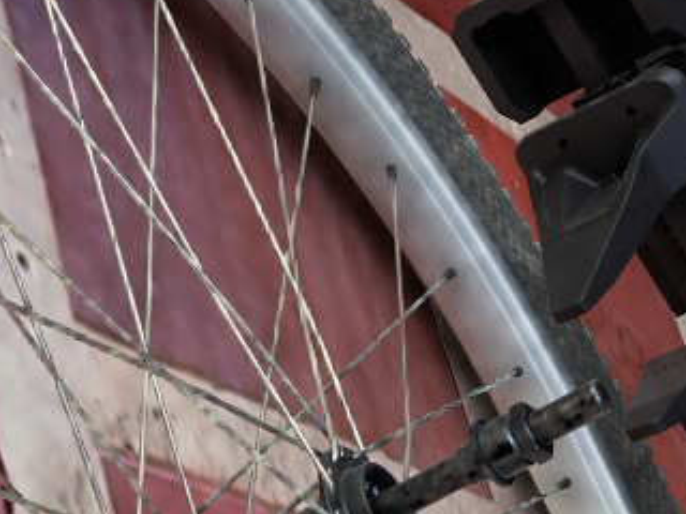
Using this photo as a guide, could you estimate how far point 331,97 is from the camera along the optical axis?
794 mm

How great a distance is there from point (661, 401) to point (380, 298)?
0.875 ft

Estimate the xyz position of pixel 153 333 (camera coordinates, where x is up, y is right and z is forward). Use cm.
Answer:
(-2.4, -5.9, 65.9)

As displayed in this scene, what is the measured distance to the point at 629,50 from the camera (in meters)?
0.610

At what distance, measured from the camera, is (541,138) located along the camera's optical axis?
60.6 centimetres

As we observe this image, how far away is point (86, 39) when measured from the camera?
0.722 meters

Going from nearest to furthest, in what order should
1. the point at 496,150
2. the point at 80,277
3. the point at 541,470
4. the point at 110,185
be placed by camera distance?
the point at 80,277 < the point at 110,185 < the point at 541,470 < the point at 496,150

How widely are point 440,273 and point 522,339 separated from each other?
41mm

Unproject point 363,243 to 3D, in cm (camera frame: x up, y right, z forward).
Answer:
(0.5, 0.8, 83.4)

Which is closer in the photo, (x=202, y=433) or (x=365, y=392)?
(x=202, y=433)

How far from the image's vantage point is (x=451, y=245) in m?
0.815

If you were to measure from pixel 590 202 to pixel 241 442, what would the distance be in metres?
0.132

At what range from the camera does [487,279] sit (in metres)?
0.817

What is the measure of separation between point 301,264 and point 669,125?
224 millimetres

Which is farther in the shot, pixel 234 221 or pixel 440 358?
pixel 440 358

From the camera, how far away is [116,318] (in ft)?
2.116

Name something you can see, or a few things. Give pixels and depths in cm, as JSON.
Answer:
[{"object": "black axle", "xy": [526, 435], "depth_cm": 53.0}, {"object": "bicycle wheel", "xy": [416, 183], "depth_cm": 80.8}]

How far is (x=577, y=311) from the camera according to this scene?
549mm
